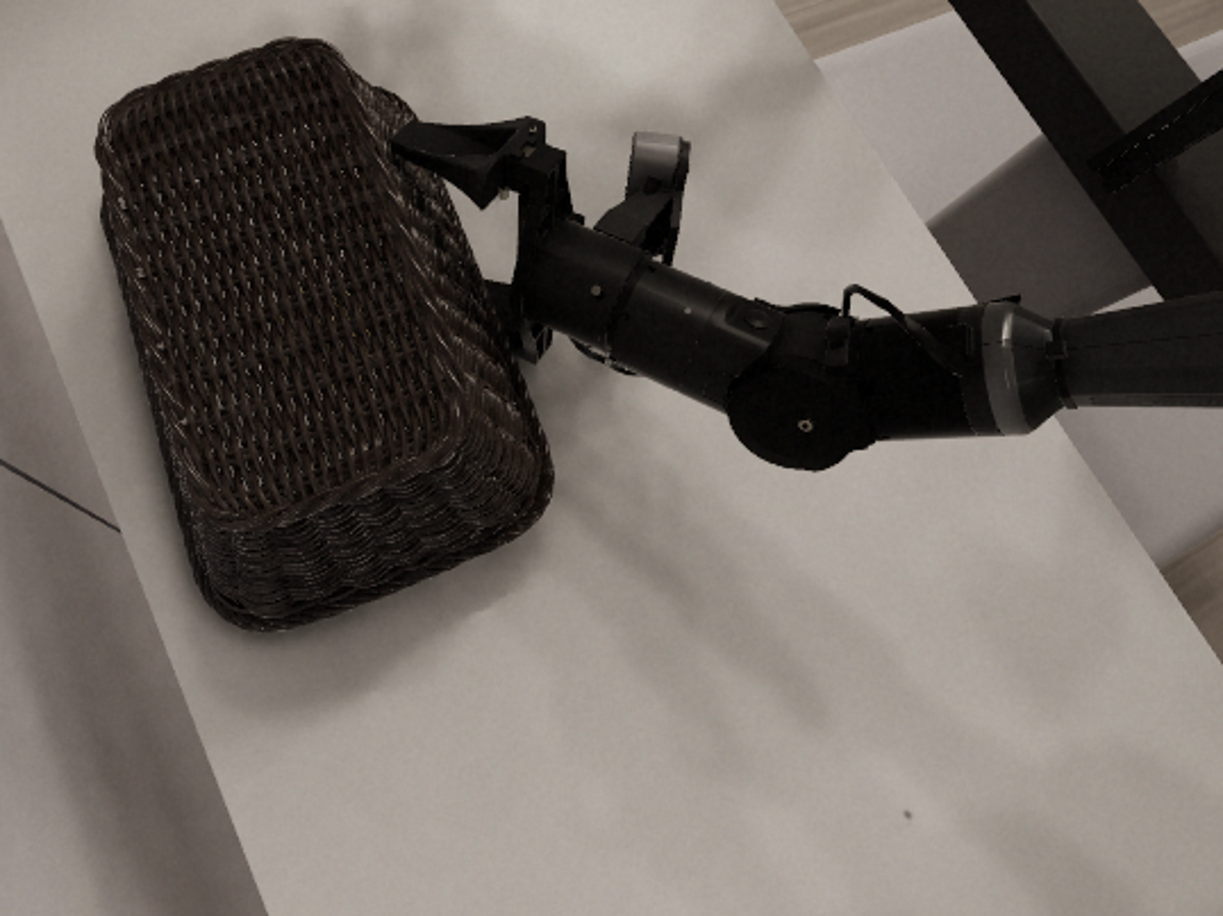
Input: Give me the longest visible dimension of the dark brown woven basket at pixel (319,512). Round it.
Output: Around 0.28 metres
